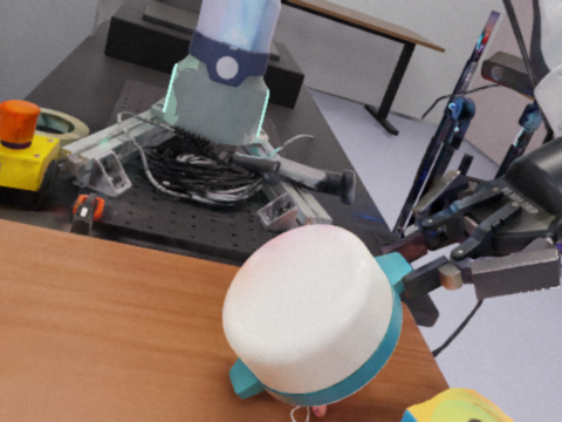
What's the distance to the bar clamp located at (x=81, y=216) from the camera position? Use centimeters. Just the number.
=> 59.9
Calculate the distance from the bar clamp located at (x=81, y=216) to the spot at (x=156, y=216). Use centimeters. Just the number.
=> 13.0
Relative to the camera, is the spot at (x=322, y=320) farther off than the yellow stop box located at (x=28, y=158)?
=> No.
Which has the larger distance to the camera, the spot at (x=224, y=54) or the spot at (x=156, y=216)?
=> spot at (x=224, y=54)
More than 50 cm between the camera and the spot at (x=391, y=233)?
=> Yes.
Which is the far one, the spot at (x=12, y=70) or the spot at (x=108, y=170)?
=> spot at (x=12, y=70)
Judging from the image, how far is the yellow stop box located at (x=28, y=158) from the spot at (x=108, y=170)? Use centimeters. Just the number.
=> 11.0
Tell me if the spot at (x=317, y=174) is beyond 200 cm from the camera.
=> No.
